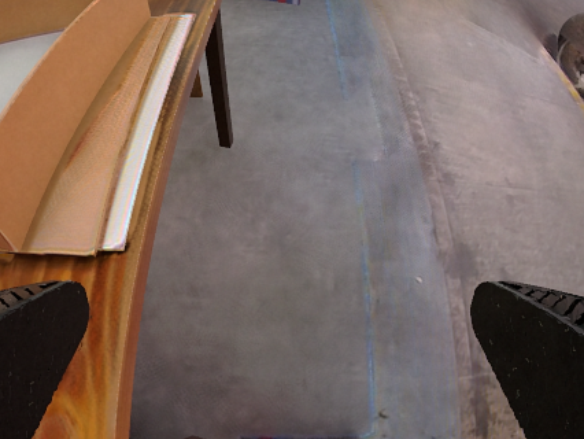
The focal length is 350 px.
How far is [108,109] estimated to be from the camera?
22.1cm

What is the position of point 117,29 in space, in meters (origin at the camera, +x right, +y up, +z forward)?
(-0.146, 0.160, 0.239)

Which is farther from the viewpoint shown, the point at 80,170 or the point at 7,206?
the point at 80,170

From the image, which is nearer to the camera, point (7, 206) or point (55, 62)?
point (7, 206)

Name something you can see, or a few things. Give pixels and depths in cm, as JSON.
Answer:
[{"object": "flat brown cardboard sheet", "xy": [78, 187], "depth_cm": 18.7}, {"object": "flat greyish-white slab", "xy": [159, 84], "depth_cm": 24.1}]

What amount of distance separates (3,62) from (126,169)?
0.258 meters

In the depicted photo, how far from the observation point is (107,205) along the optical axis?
18.6 centimetres

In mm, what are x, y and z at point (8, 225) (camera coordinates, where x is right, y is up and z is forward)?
(-159, -3, 152)

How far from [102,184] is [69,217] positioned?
1.12 inches

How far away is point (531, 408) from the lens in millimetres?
43

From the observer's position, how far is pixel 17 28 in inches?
10.99

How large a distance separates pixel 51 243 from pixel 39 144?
6.3 cm

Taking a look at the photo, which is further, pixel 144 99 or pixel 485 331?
pixel 144 99

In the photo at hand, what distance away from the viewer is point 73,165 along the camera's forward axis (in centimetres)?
19.5

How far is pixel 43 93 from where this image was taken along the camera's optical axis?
16.9 centimetres

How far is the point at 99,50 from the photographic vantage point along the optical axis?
0.221 m

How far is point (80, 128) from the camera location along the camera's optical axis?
0.693ft
